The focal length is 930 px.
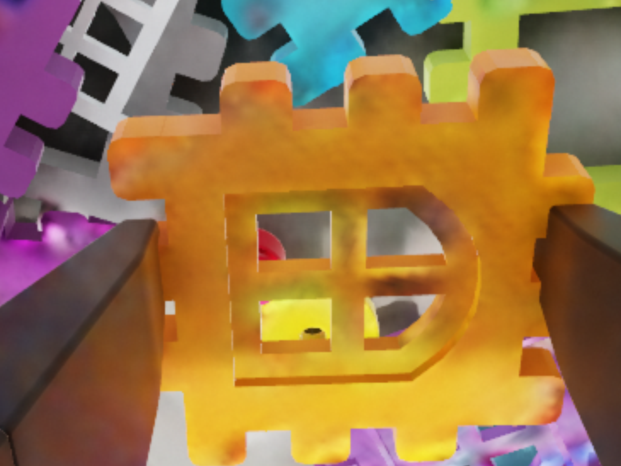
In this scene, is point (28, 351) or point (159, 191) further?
point (159, 191)

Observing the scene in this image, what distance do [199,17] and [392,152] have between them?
1.95 inches

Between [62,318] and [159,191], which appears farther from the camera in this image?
[159,191]

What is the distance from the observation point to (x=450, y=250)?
111 mm

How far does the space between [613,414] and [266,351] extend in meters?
0.043

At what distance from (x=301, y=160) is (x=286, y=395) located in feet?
0.107

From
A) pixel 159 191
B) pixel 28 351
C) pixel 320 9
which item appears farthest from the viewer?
pixel 320 9

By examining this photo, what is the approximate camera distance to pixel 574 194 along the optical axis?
0.106 meters

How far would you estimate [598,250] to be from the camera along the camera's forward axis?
9.3 cm

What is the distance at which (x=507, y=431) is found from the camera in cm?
16.6

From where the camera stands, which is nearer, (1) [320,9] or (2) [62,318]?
(2) [62,318]

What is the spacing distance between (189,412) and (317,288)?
2.4cm

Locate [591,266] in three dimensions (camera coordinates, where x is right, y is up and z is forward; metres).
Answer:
(0.028, -0.003, 0.095)

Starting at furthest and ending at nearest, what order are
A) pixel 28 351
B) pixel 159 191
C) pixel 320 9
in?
pixel 320 9, pixel 159 191, pixel 28 351

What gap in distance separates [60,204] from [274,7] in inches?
1.85

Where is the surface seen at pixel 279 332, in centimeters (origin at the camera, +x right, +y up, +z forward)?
(-0.5, -1.7, 16.0)

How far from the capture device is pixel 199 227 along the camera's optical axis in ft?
0.349

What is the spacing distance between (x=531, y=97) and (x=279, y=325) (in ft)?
0.238

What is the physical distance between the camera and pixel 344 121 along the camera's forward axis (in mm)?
103

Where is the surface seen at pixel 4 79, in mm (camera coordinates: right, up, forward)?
(-41, 21, 123)

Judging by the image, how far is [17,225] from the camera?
15.4 cm

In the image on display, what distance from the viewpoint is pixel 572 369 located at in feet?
0.335

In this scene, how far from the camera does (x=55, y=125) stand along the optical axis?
0.128 m
